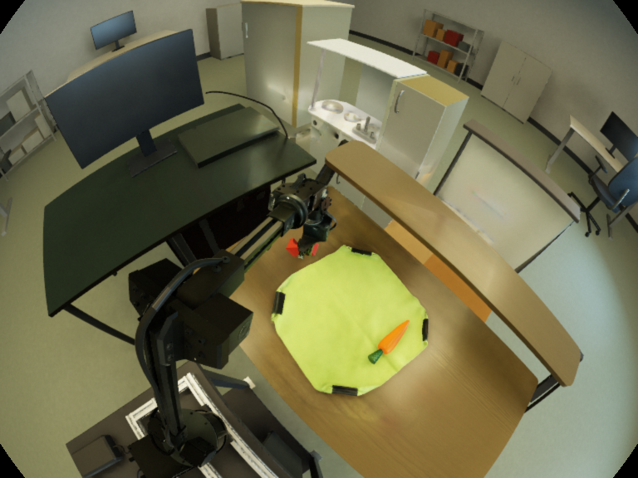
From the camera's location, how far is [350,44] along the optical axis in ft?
3.875

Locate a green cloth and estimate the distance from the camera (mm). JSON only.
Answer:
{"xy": [331, 317], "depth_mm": 517}

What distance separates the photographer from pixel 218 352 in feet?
0.534

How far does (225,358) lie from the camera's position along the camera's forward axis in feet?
0.569

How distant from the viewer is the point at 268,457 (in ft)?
1.181

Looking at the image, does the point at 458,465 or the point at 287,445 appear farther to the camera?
the point at 287,445

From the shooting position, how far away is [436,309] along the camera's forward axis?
1.777 ft

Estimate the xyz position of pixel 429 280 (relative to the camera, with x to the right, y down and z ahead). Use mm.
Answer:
(264, 98, 583)

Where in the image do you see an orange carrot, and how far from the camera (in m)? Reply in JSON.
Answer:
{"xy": [390, 342], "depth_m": 0.468}

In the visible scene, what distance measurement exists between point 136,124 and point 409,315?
1.073 meters

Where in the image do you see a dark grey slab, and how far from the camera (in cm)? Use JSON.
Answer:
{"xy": [206, 149], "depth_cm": 87.7}

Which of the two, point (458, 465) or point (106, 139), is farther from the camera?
point (106, 139)

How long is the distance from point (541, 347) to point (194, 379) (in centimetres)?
69.6

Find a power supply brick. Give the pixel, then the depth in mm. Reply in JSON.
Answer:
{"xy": [106, 441], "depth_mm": 287}

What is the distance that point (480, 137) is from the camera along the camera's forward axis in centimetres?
55.7

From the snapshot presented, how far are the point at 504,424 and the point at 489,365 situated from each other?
0.158 meters

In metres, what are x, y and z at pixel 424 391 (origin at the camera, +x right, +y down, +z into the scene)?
(0.215, 0.309, 0.437)

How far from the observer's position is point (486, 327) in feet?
1.699

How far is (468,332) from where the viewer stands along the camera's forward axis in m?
0.511

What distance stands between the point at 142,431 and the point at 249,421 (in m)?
0.589

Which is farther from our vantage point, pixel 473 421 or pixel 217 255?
pixel 473 421
